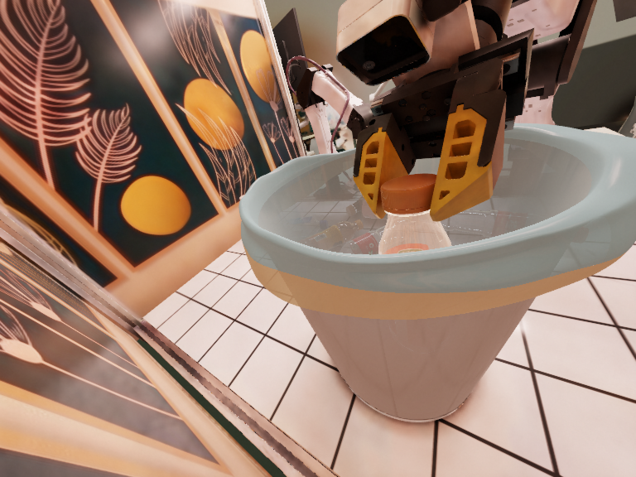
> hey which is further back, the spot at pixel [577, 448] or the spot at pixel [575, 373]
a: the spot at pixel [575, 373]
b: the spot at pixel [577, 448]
a
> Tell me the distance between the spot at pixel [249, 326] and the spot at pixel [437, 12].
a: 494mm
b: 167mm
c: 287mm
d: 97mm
a
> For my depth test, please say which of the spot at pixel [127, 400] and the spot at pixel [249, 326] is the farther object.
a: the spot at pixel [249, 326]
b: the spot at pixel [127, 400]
a
